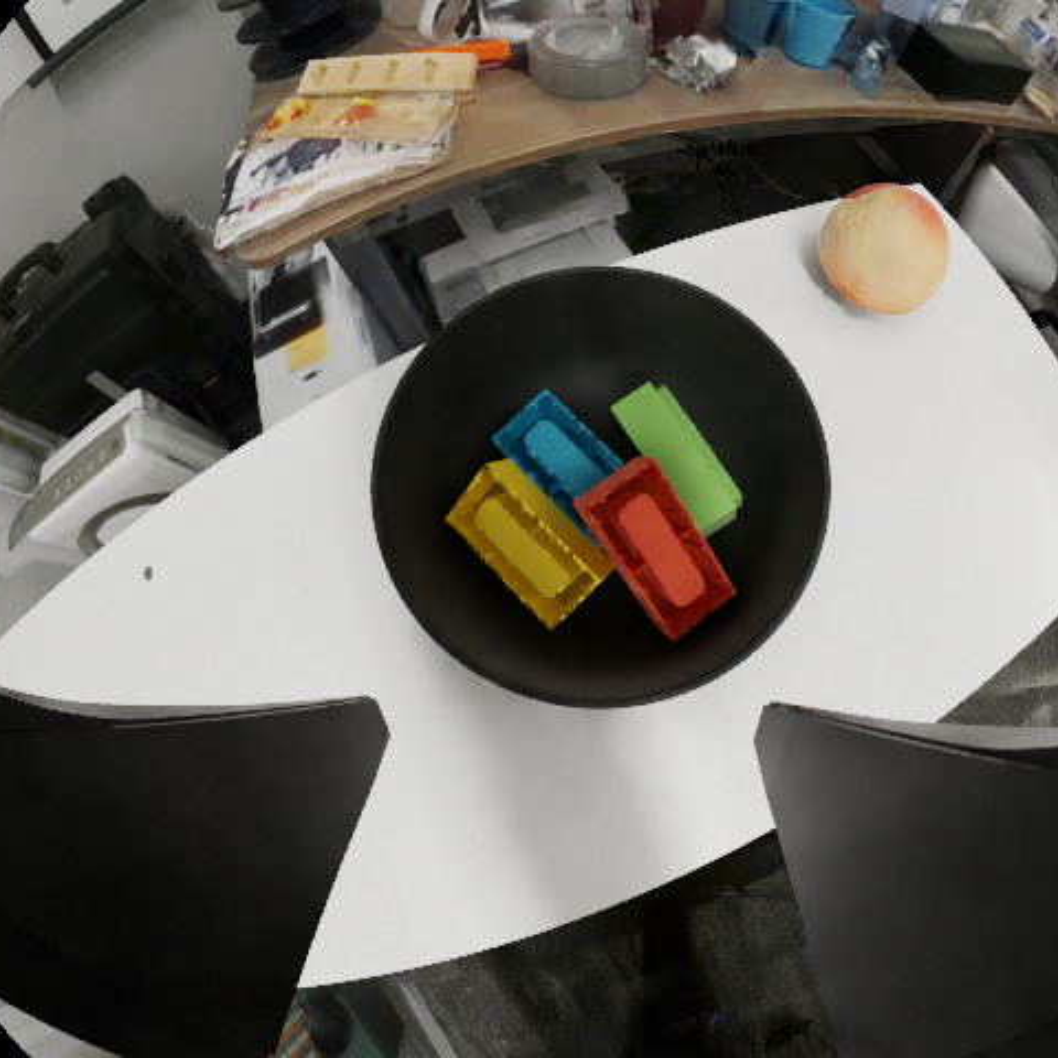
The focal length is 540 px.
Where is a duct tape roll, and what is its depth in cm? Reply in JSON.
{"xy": [594, 42], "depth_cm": 39.9}
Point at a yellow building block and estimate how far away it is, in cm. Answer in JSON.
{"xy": [501, 497], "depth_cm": 21.2}
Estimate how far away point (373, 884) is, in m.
0.21
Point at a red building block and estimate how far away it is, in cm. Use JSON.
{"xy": [653, 534], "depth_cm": 19.5}
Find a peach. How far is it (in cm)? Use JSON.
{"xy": [891, 256], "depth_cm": 21.4}
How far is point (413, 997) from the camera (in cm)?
77.8
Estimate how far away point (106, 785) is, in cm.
3.1
